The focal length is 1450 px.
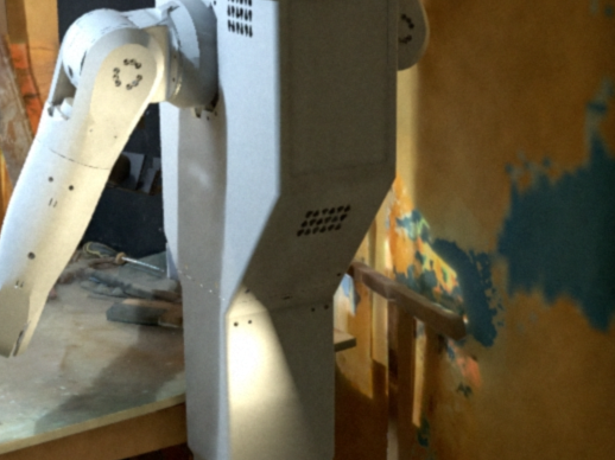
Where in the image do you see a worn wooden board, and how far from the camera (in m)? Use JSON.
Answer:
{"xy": [2, 68], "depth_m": 2.826}

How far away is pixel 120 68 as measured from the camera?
1.93 metres

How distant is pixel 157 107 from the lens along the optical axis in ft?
9.43

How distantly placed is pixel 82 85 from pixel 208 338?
0.44 meters

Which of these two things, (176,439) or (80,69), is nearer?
(80,69)

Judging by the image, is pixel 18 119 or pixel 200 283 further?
pixel 18 119

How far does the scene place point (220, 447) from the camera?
85.30 inches

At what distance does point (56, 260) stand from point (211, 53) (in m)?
0.36

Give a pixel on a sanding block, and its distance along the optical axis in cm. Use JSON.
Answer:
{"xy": [128, 312], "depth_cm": 266.6}

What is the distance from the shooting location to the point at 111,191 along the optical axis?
296.4 centimetres

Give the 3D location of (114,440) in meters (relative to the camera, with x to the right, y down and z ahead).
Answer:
(-0.315, 0.344, 2.355)

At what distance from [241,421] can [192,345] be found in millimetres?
146

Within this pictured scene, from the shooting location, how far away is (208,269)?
6.923 feet

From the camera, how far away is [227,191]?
2014 mm

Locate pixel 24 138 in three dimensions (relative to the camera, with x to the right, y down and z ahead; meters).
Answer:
(-0.562, -0.183, 2.866)

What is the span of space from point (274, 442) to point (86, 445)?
0.34 metres

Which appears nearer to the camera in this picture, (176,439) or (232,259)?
(232,259)

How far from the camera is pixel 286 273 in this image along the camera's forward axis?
205.0 cm

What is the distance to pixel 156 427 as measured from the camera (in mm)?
2395
